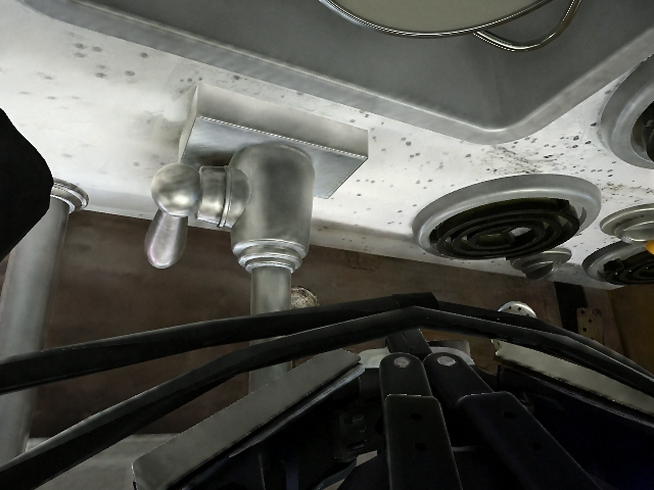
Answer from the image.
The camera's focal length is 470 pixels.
**The hob knob located at [546, 266] is how far from the tap lever located at [182, 186]? Round it.**
14 inches

**What's the additional depth of the hob knob located at [546, 266] compared with pixel [469, 155]? Round it.**
6 inches

**How far off is the tap lever located at [182, 186] from whoever took this picture? Round it.**
8 inches

**Is pixel [158, 20] located more distant from the camera compared to pixel [246, 201]?**
nope

**Please compute the straight-line distance between pixel [514, 211] and pixel [158, 20]. Round it.**
9 inches

**Who's farther from the camera here, pixel [548, 390] or pixel [614, 66]?**
pixel [614, 66]

